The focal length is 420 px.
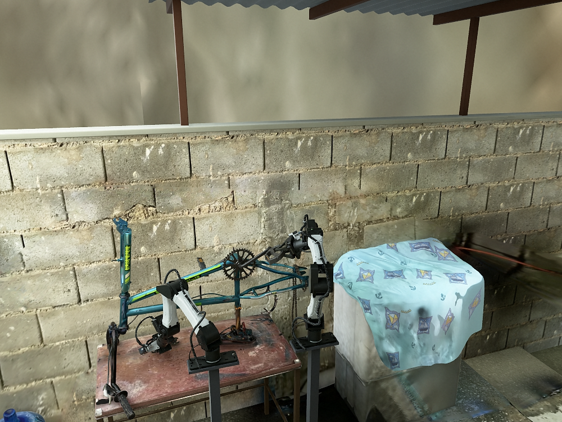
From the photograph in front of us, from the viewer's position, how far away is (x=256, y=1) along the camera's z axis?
2.494 m

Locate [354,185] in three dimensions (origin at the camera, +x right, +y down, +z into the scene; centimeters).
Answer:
(45.3, -15.8, 260.6)

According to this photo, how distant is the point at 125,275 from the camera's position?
6.019ft

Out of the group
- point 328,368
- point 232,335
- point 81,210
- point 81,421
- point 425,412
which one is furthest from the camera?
point 328,368

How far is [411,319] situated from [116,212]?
168.5cm

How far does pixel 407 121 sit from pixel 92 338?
2.205 m

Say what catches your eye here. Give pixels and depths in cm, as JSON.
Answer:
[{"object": "light blue printed cloth", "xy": [429, 278], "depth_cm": 246.9}]

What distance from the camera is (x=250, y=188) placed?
237.2 cm

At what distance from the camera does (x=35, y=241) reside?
2066 mm

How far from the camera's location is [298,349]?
1857mm

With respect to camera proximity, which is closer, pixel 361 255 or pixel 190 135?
pixel 190 135

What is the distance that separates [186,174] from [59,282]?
84.8 centimetres

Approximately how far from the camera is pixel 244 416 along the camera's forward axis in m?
2.711

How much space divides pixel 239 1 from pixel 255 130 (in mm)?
938

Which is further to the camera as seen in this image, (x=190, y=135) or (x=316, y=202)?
(x=316, y=202)

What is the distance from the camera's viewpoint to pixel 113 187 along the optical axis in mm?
2119

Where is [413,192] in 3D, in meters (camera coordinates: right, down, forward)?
(0.869, -0.120, 2.771)

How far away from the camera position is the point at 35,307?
2.151m
